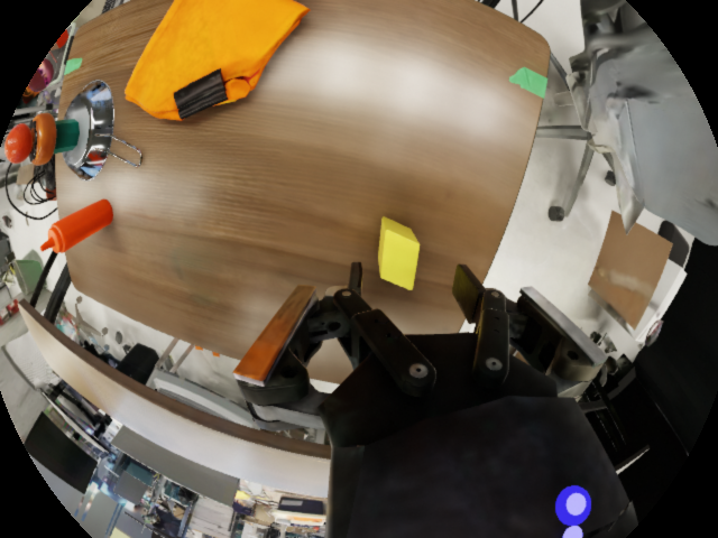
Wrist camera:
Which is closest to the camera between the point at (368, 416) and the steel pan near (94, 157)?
point at (368, 416)
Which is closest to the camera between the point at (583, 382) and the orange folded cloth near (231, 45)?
point at (583, 382)
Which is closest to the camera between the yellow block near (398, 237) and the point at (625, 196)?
yellow block near (398, 237)
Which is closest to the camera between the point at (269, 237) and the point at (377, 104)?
point at (377, 104)
